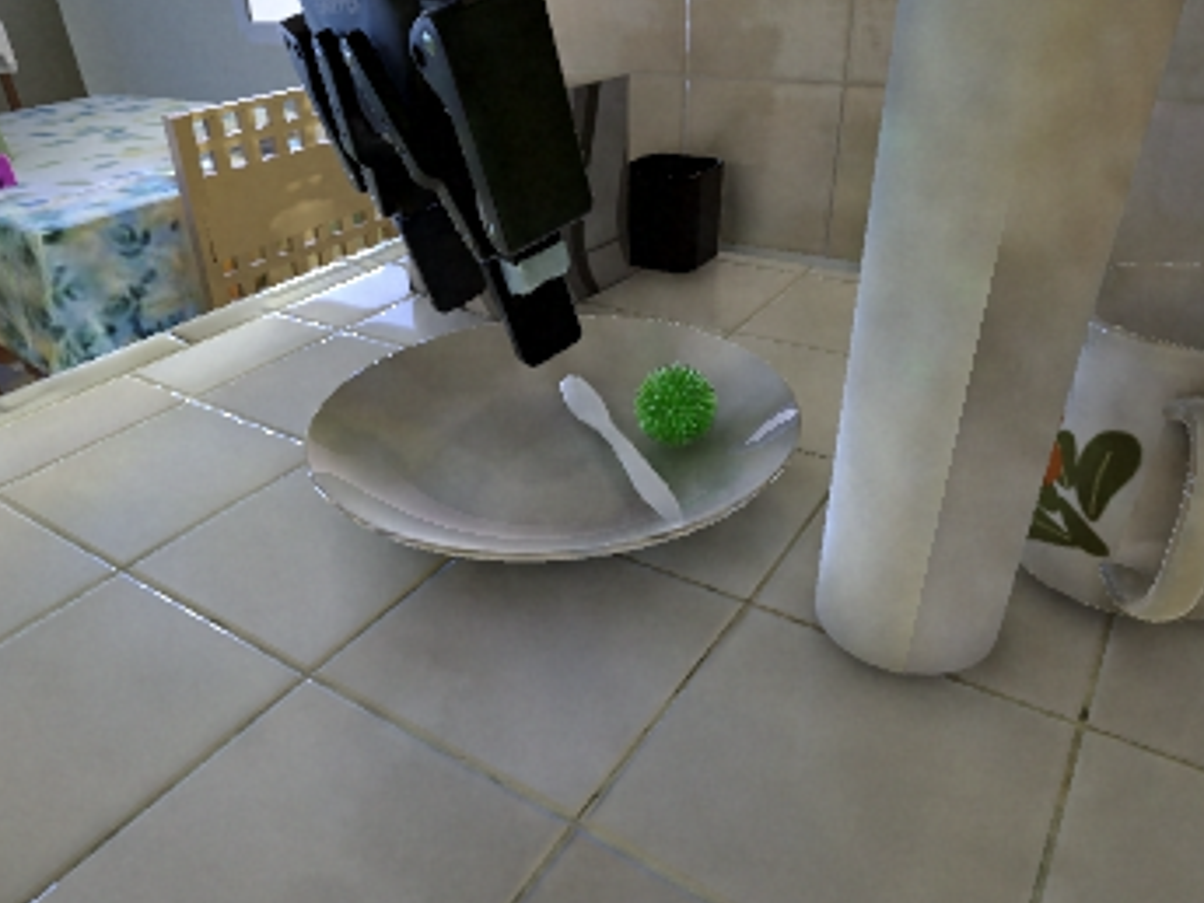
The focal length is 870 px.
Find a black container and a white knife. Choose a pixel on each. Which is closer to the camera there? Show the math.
Black container: pixel (680, 222), depth ≈ 58.7 cm
White knife: pixel (579, 400), depth ≈ 42.8 cm
Compare the depths: 42.8 < 58.7
Closer to the camera: white knife
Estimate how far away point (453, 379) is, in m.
0.453
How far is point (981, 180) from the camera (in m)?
0.203
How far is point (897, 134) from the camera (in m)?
0.216
